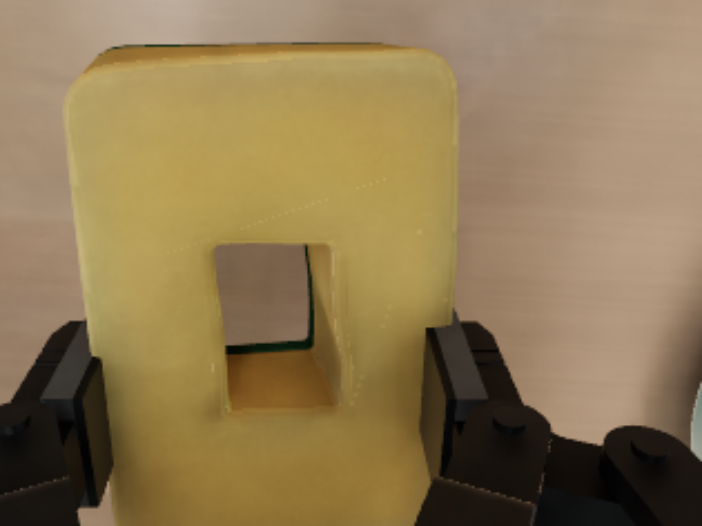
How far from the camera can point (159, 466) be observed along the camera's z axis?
135 mm

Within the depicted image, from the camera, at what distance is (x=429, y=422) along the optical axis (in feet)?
0.44

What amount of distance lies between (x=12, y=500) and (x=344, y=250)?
6.4 centimetres

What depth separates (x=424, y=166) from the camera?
0.12 metres

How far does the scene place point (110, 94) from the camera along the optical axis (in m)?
0.11

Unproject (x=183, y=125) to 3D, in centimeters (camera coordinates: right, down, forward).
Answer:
(-2.6, -2.1, 11.3)

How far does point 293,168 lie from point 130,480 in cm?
6.5

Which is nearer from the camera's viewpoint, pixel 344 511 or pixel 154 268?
pixel 154 268

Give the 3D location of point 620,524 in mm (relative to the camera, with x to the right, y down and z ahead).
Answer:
(37, 36, 105)

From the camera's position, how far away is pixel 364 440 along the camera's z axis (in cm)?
14.3

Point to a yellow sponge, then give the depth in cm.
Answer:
[339, 486], 14.6 cm

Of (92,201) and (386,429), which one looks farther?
(386,429)

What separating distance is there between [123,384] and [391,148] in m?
0.06

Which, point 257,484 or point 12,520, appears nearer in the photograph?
point 12,520

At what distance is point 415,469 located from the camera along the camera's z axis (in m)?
0.15

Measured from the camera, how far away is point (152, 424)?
0.432 ft

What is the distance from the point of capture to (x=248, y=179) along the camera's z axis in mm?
118
